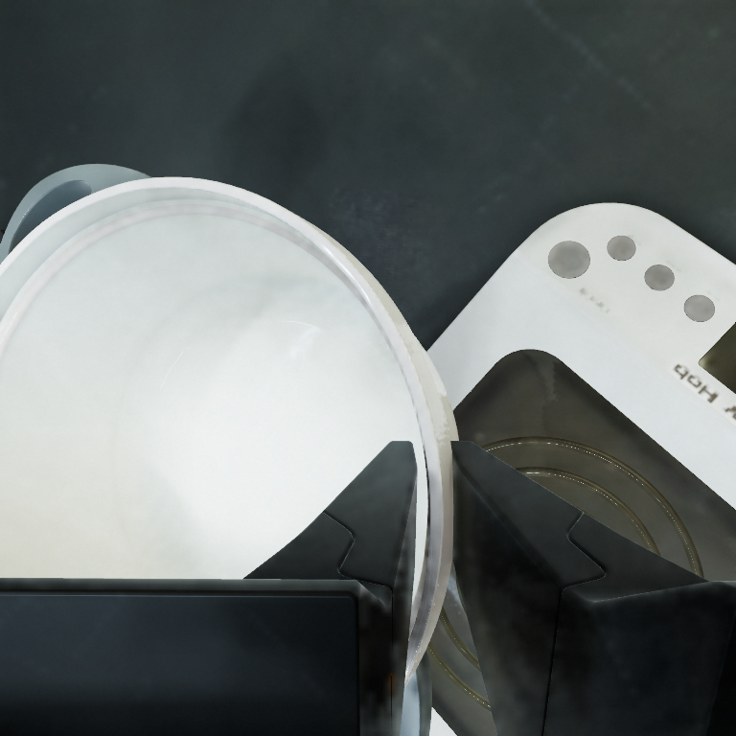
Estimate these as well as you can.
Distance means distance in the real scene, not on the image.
straight-line distance the point at (262, 558) to the point at (199, 71) ... 23.1 centimeters.
the point at (199, 71) depth value ... 28.2 centimeters.
camera depth of the point at (504, 250) ... 22.8 centimeters.
farther object (the point at (262, 558) | the point at (467, 632)) ... The point at (467, 632).
3D distance between the point at (220, 333) and the point at (563, 332) ... 10.5 centimeters.
sensor-to-point at (220, 333) distance ... 17.3 centimeters.
estimated 3D distance, the point at (504, 250) to the point at (467, 632) ... 13.7 centimeters.
